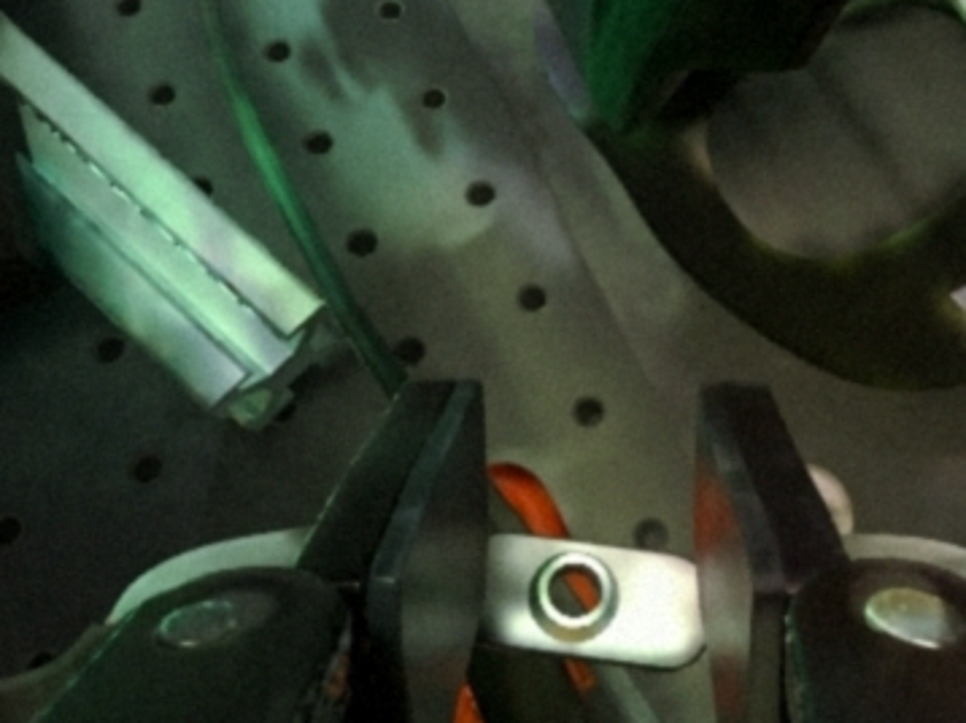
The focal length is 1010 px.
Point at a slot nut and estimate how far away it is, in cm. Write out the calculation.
Pixel: (519, 573)
Edge pixels: (587, 663), (604, 542)
Size in pixels = √((604 - 587)² + (663 - 542)²) = 122 px
Real size ≈ 1.1 cm
Depth = focal length · real size / size in pixels = 1010 · 1.1 / 122 = 9.1 cm
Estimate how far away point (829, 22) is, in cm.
16.9
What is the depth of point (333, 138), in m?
0.21
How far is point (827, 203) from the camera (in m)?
0.22
